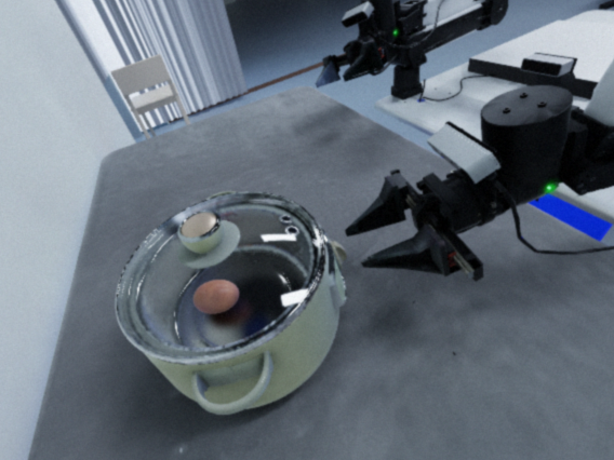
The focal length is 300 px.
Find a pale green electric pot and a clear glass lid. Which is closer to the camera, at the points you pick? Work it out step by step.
Pale green electric pot: at (264, 380), depth: about 24.6 cm
Clear glass lid: at (201, 257), depth: about 30.7 cm
Depths: 24.6 < 30.7
Answer: pale green electric pot
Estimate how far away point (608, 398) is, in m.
0.280
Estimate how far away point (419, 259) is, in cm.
33.4
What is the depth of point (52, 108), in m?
0.824
